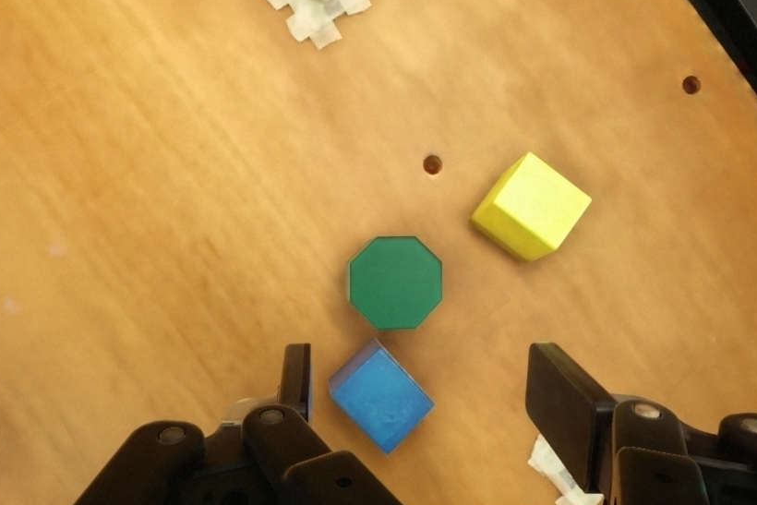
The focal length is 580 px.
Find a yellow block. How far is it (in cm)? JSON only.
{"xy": [522, 209], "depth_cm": 24.5}
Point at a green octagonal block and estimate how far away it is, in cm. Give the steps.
Location: (400, 274)
Edges: (345, 282), (441, 282)
Size in the image = 441 - 345 = 96 px
True size ~ 4.0 cm
Distance = focal length * true size / size in the image = 580 * 4.0 / 96 = 24.2 cm
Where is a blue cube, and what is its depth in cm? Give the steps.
Location: (381, 412)
Edges: (347, 361), (412, 429)
Size in the image = sqrt((412 - 347)**2 + (429 - 361)**2) = 94 px
True size ~ 4.1 cm
Distance = focal length * true size / size in the image = 580 * 4.1 / 94 = 25.3 cm
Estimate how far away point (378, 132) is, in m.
0.27
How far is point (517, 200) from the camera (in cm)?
24.5
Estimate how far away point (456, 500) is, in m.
0.27
